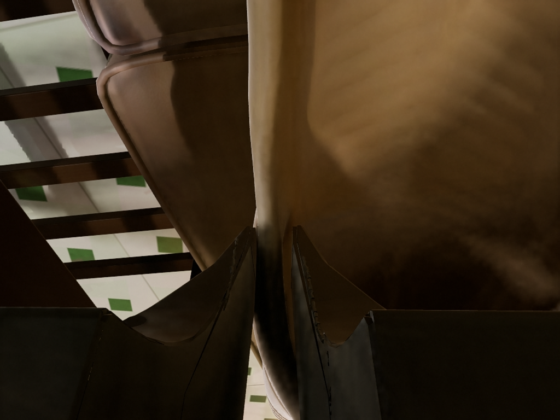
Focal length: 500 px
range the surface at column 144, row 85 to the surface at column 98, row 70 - 42cm
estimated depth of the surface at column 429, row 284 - 19cm
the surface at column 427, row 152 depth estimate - 14cm
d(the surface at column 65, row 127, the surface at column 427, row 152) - 58cm
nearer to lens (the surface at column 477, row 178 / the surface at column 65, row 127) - the surface at column 477, row 178
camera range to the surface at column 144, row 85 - 19cm
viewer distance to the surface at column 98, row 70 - 57cm
